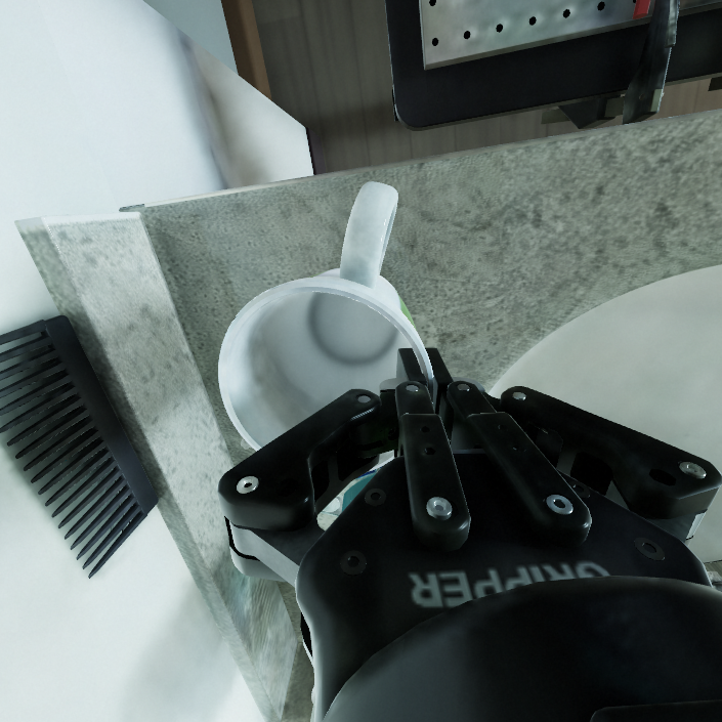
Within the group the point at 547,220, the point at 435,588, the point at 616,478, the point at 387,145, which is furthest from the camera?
the point at 387,145

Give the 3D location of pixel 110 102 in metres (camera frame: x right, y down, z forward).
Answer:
(-0.189, -0.196, 0.262)

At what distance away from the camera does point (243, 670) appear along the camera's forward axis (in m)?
0.37

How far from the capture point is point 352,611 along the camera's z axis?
63 millimetres

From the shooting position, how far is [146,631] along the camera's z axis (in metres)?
0.26

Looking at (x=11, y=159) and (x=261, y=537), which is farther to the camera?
(x=11, y=159)

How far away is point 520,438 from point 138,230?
0.945 ft

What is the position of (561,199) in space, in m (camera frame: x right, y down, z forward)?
(0.138, -0.111, 0.232)

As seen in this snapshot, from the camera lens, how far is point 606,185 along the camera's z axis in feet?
0.74

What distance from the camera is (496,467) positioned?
0.297 feet

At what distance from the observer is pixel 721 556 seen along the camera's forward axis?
0.38 m

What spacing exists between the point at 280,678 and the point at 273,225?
497 millimetres

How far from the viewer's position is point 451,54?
0.28m

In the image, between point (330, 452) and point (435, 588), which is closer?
point (435, 588)

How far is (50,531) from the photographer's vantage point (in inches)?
7.91

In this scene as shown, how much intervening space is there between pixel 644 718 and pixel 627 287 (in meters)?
0.30

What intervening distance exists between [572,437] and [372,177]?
0.21 m
